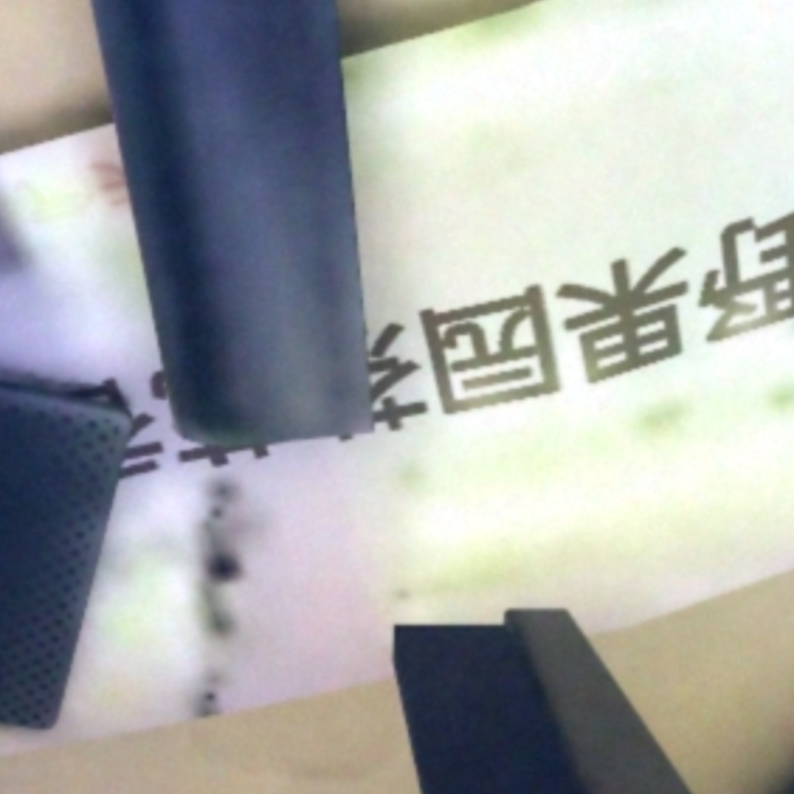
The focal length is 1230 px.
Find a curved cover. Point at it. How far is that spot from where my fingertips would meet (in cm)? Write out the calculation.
Where the fingertips would meet: at (143, 750), depth ≈ 8.4 cm
Curved cover: at (268, 130), depth ≈ 11.4 cm
Ahead = object depth - fingertip depth = 11.4 - 8.4 = 3.0 cm
Right of the fingertips ≈ 0.9 cm
Down from the fingertips ≈ -4.6 cm
Total distance = √(ahead² + right² + down²) = √(3.0² + 0.9² + (-4.6)²) = 5.6 cm
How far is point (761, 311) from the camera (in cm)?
13.3
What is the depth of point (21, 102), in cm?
12.2
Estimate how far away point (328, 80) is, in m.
0.111
